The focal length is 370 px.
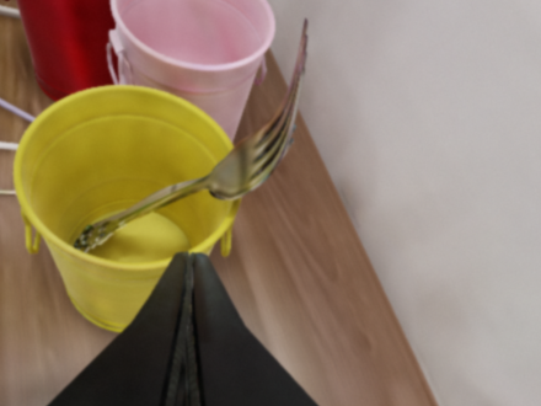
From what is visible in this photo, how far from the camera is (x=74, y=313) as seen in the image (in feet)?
0.680

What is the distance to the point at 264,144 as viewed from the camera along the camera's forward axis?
13.3 centimetres

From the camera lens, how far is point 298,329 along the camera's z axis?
24.9 centimetres

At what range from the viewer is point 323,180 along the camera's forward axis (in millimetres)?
319

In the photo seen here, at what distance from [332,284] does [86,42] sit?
236 mm

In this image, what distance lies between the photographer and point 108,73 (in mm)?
266

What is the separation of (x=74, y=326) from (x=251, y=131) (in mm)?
206

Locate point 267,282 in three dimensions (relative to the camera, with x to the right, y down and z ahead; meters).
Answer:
(-0.004, 0.055, 0.259)

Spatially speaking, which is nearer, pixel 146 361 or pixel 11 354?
pixel 146 361

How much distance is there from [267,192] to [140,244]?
10.7 cm

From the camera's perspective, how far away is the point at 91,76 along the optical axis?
260 millimetres

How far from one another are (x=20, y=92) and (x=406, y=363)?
348 mm

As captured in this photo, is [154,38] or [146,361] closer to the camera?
[146,361]

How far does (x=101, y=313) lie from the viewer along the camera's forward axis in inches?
7.24

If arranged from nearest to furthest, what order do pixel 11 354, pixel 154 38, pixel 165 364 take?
pixel 165 364, pixel 11 354, pixel 154 38

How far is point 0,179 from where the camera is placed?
0.233 metres

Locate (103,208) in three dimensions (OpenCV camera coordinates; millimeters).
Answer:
(-113, 4, 236)
